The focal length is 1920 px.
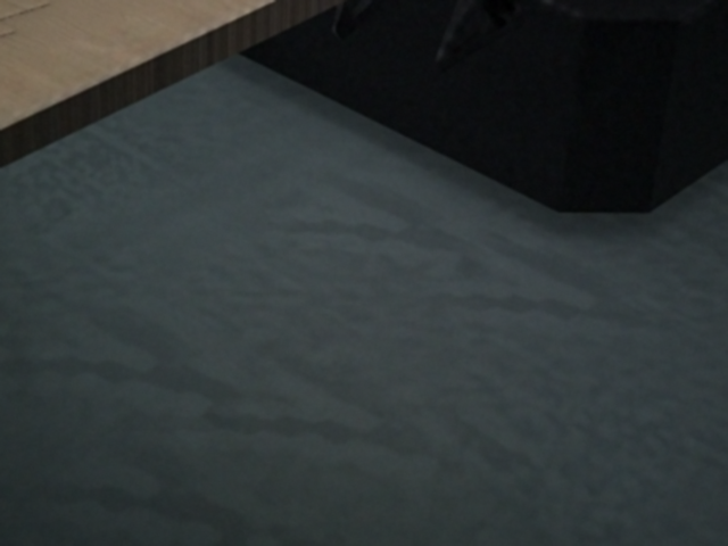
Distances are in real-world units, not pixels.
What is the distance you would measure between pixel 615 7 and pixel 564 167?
16.3 cm

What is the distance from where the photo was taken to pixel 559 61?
1762 millimetres

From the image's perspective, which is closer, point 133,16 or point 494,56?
point 133,16

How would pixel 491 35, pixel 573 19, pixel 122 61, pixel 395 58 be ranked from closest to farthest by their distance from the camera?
pixel 122 61
pixel 491 35
pixel 573 19
pixel 395 58

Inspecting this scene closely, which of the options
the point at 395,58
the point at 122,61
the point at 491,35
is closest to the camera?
the point at 122,61

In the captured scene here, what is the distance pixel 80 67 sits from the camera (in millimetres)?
903

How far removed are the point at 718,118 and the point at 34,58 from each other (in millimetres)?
1093

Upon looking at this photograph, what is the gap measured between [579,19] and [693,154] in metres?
0.222

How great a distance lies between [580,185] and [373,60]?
0.844 feet

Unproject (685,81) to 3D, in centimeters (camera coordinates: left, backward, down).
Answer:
(-29.9, -178.8, -17.9)

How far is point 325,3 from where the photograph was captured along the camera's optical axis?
3.288ft

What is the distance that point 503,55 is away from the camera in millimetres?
1805

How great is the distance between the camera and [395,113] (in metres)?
1.938

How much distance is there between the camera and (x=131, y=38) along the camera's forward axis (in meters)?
0.929

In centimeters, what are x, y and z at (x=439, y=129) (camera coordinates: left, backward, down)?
(-7.5, -190.4, -14.3)

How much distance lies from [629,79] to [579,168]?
104 millimetres

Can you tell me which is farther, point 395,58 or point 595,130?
point 395,58

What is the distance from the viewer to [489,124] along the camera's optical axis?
1.855 m

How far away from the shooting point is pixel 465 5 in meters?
1.404

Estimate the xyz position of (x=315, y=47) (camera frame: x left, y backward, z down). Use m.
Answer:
(0.050, -1.978, -0.233)

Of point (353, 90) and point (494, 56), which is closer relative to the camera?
point (494, 56)

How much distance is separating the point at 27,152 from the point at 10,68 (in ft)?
0.161

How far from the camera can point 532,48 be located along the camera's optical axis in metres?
1.776
